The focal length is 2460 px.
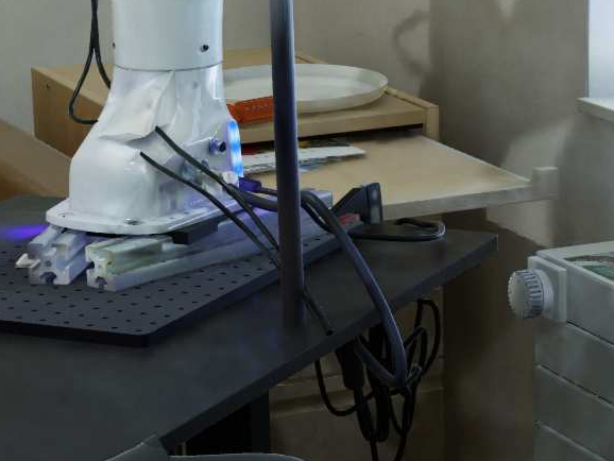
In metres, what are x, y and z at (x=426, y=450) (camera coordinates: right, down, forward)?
(0.163, 0.302, 3.359)

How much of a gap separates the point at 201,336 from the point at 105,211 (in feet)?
0.748

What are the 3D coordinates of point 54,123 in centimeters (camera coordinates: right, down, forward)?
(-36.0, -15.2, 352.7)

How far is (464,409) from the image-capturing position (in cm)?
352.4

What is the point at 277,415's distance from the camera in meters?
3.255

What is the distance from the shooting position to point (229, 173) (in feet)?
7.864

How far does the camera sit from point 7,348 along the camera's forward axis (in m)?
2.212

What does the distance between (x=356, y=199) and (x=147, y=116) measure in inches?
12.05

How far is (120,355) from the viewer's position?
217.9 centimetres

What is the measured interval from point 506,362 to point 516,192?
1.607 ft

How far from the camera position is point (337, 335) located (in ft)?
7.311

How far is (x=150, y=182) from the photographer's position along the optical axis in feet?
7.827

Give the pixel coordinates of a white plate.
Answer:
(363,86)

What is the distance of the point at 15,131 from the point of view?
337.0 cm
